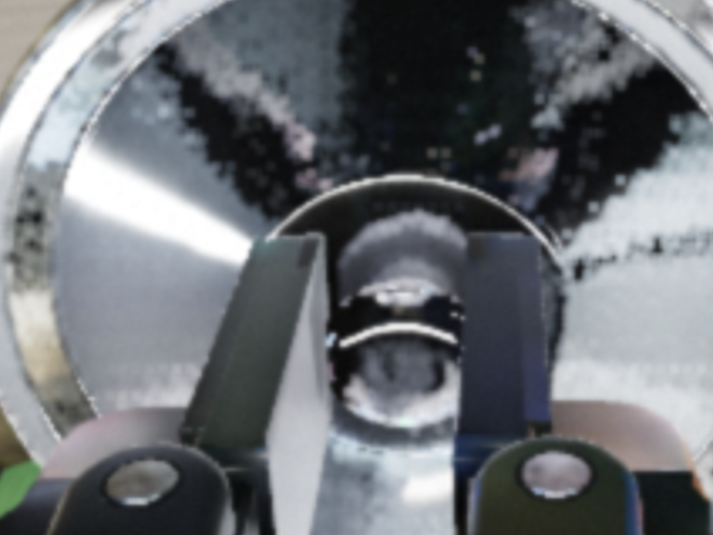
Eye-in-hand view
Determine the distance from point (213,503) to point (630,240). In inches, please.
2.5 in
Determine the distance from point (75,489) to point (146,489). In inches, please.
0.2 in
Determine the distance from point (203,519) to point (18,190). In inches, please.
2.5 in
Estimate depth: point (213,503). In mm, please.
98 mm
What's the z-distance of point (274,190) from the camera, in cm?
14.5 cm
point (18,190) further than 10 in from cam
no
